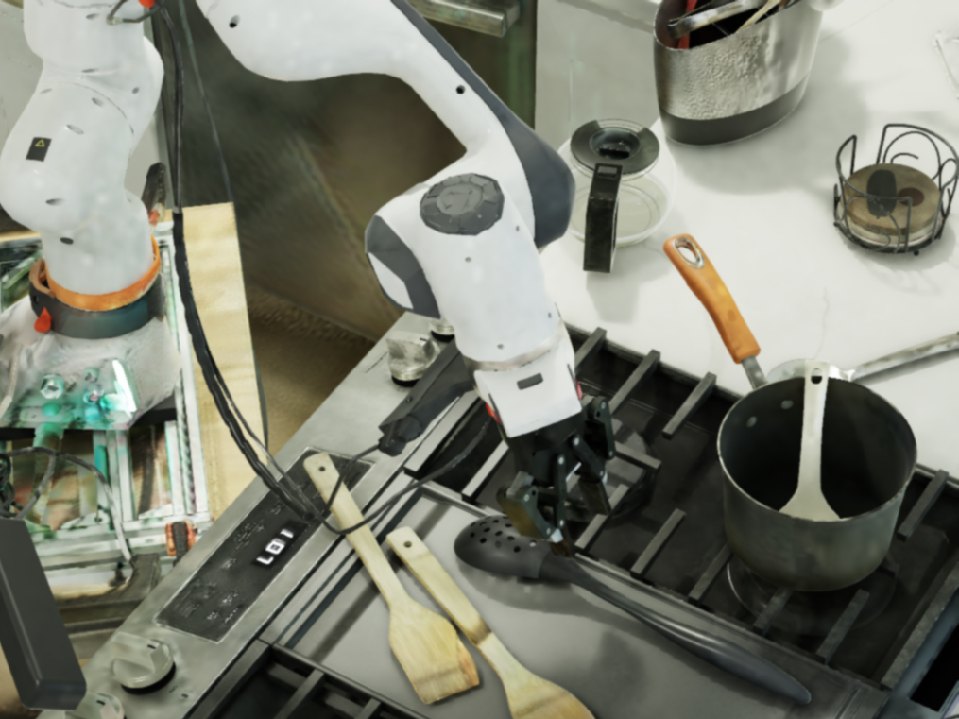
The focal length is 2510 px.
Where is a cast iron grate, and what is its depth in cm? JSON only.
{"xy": [360, 713], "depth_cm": 215.2}
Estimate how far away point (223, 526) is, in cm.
236.9
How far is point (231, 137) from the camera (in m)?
3.501
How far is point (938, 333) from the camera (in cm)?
247.3
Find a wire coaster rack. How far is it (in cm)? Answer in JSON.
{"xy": [855, 241], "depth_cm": 254.6}
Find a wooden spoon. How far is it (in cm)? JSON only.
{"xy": [555, 714], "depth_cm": 214.1}
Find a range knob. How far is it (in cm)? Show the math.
Location: (138, 653)
Endpoints: (134, 687), (144, 638)
Apparent span = √((144 - 134)² + (687 - 638)²) = 50 px
True span ≈ 4.4 cm
Distance from the camera = focal length × true span / apparent span = 2510 × 4.4 / 50 = 220.9 cm
